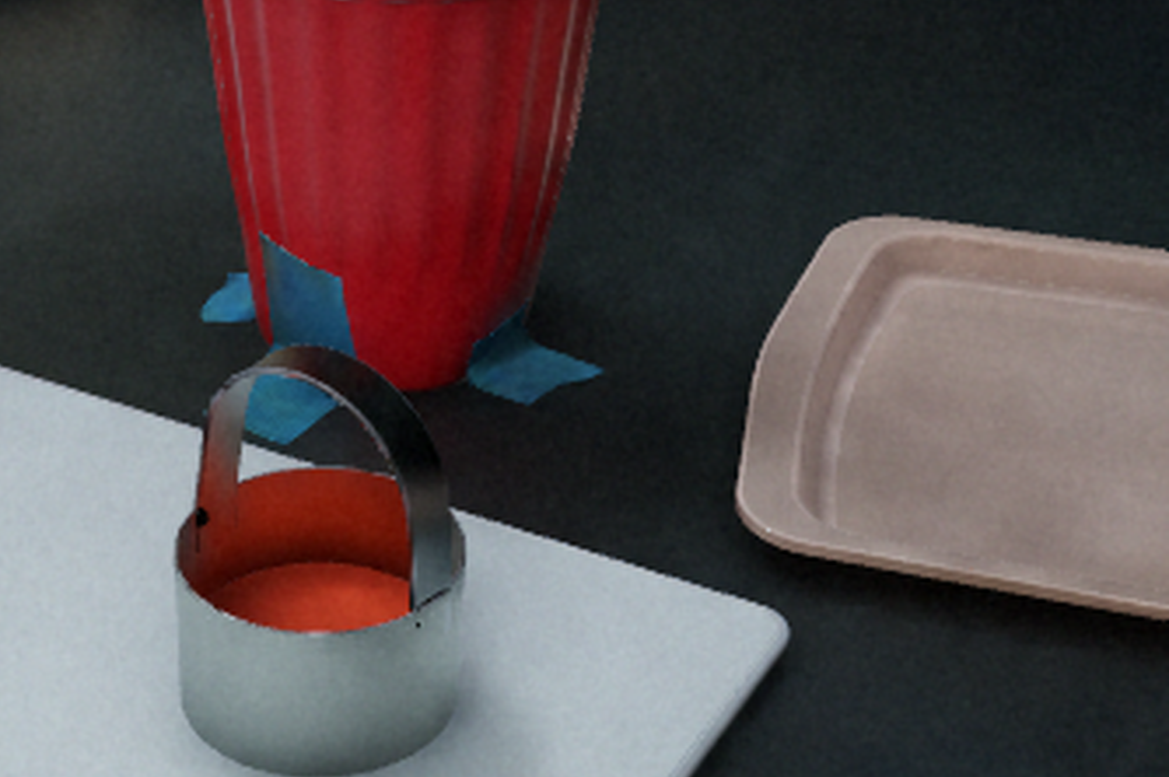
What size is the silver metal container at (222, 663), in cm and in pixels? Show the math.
Real size ≈ 8.1 cm
Edge pixels: (318, 347), (318, 776)
Size in pixels = 776 − 347 = 429 px
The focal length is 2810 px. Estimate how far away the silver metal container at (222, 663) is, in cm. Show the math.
Distance = focal length × real size / size in pixels = 2810 × 8.1 / 429 = 53.1 cm
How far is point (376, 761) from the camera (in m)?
0.530
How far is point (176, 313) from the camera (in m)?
0.682
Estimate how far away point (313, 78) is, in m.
0.597
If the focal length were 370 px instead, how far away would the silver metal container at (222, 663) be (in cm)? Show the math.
Distance = focal length × real size / size in pixels = 370 × 8.1 / 429 = 7.0 cm
